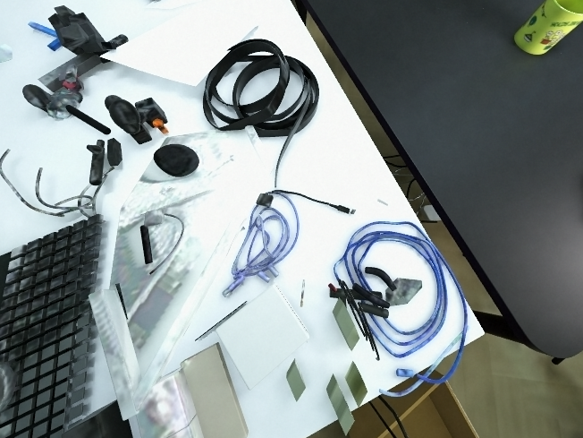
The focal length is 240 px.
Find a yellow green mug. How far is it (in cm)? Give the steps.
Pixel: (563, 20)
Endpoints: (539, 6), (567, 33)
Size in pixels = sqrt((567 - 539)**2 + (33 - 6)**2) = 39 px
Actual size ~ 8.4 cm
Distance = focal length * actual size / size in pixels = 240 * 8.4 / 39 = 51.7 cm
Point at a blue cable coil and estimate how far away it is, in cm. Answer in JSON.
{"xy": [385, 233], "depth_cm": 45.3}
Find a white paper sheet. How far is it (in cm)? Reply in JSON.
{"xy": [179, 55], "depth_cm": 54.7}
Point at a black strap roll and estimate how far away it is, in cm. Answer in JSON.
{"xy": [263, 61], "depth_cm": 55.7}
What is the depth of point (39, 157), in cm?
50.3
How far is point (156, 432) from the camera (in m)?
0.325
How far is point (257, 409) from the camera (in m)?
0.373
